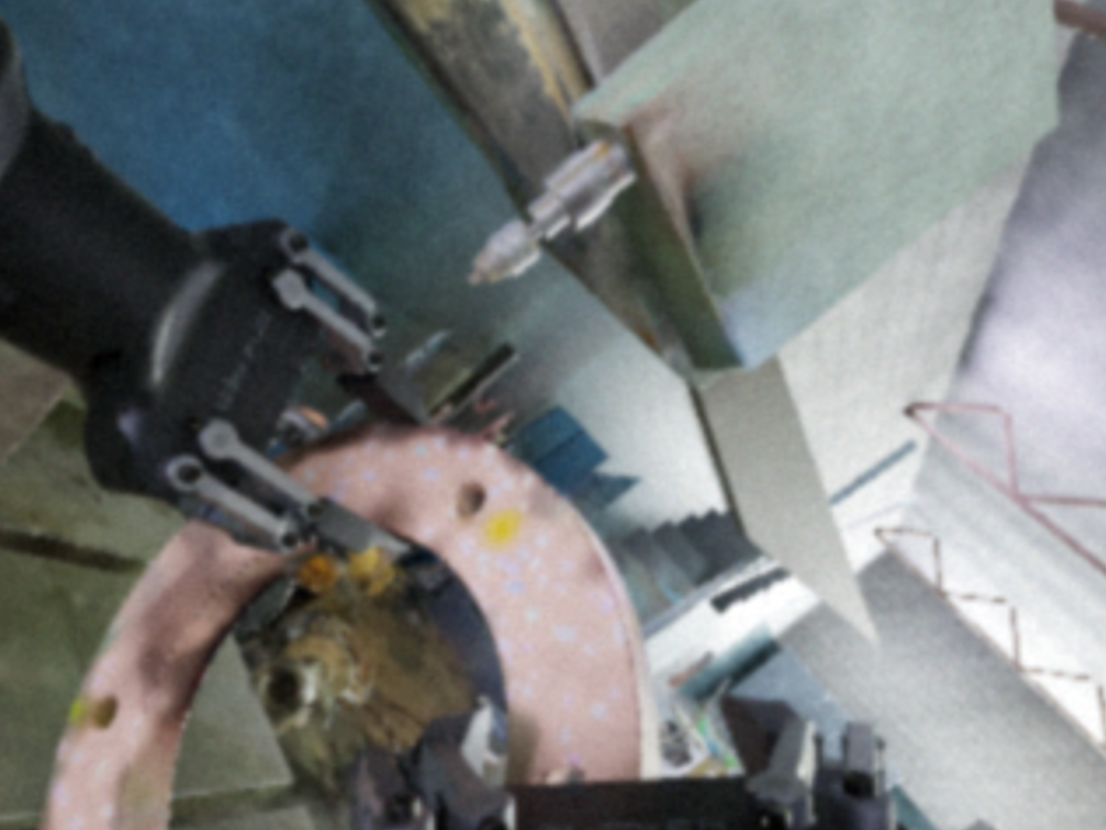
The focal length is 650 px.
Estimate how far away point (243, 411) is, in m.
0.194
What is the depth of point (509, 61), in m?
0.847
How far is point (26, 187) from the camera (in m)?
0.132
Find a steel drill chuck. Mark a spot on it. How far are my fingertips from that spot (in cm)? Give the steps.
Where the fingertips would meet: at (603, 700), depth ≈ 22.4 cm
Steel drill chuck: at (498, 264), depth ≈ 86.1 cm
Ahead = object depth - fingertip depth = 86.1 - 22.4 = 63.7 cm
Right of the fingertips ≈ -11.3 cm
Down from the fingertips ≈ -37.2 cm
Straight-line distance = √(ahead² + right² + down²) = √(63.7² + (-11.3)² + (-37.2)²) = 74.6 cm
